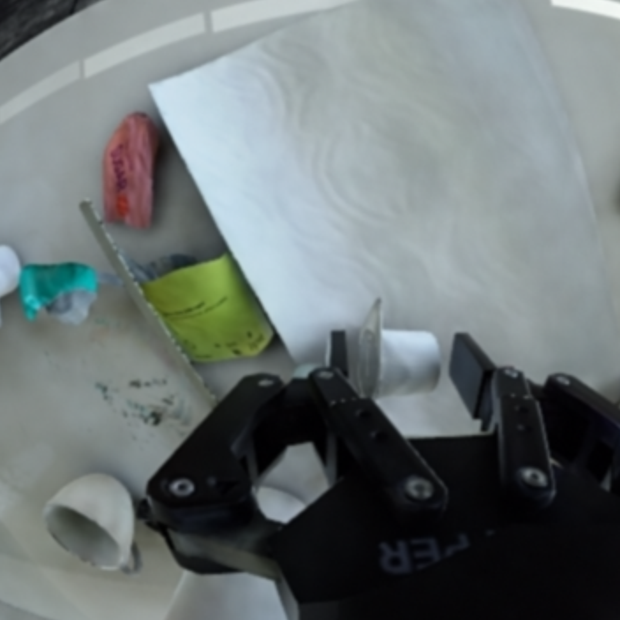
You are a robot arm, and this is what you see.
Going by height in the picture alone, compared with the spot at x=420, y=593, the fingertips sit higher.
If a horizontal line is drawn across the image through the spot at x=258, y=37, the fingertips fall below it.
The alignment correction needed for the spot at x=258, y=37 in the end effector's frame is 2 inches left and 6 inches up.
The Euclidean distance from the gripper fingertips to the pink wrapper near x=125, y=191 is 6 inches.
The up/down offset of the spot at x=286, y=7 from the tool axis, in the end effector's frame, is 6 inches up.
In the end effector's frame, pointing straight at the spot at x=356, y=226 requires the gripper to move up.
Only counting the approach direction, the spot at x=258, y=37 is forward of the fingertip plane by 1 inch.
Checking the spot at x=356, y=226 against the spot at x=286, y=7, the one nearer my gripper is the spot at x=356, y=226.
